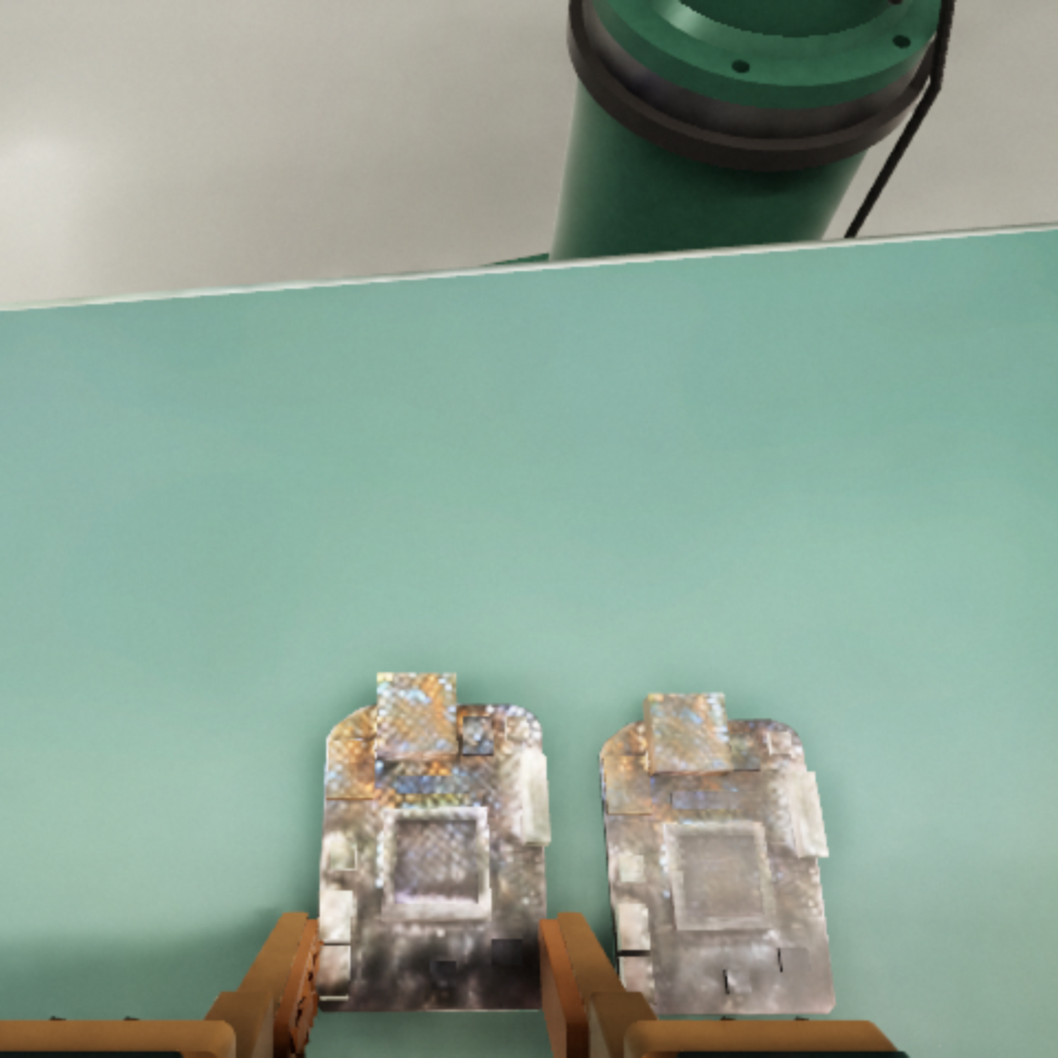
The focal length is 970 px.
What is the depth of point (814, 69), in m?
0.342
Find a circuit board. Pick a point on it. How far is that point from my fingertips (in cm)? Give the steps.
Where the fingertips would meet: pixel (432, 954), depth ≈ 16.1 cm
Circuit board: pixel (395, 856), depth ≈ 16.5 cm
Ahead = object depth - fingertip depth = 16.5 - 16.1 = 0.4 cm
Right of the fingertips ≈ -0.6 cm
Down from the fingertips ≈ -1.5 cm
Total distance = √(ahead² + right² + down²) = √(0.4² + (-0.6)² + (-1.5)²) = 1.7 cm
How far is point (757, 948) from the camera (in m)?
0.172
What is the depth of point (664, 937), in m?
0.173
